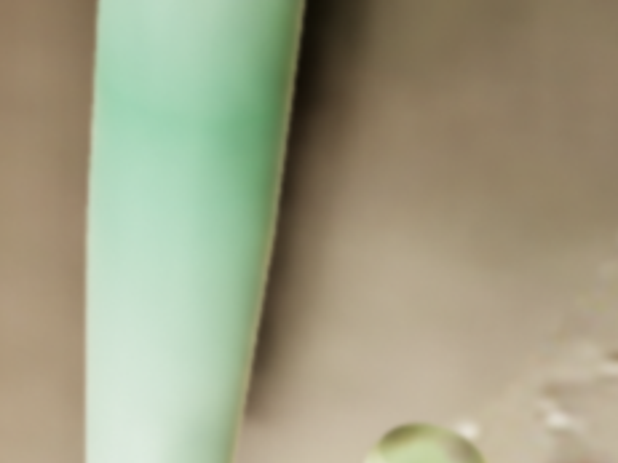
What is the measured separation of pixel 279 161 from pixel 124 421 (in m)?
0.029

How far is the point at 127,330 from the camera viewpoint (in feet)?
0.480

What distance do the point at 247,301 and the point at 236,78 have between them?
24 mm

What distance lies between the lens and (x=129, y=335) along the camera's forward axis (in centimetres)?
14.6

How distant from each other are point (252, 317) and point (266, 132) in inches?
0.80

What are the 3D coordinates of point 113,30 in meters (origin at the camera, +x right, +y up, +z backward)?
(-0.015, 0.015, -0.131)

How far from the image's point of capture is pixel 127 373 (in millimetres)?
149

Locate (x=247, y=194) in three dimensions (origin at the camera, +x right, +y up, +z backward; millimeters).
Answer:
(-5, 3, -139)

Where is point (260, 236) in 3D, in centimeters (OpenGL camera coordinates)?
(-0.4, 0.0, -14.3)

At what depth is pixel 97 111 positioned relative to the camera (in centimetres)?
13.8

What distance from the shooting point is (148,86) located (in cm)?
13.1

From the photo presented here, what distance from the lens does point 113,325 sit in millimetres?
147

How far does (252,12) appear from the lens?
0.128 meters

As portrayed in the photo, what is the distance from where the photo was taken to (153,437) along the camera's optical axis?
0.502ft

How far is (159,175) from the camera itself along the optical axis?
0.445 feet
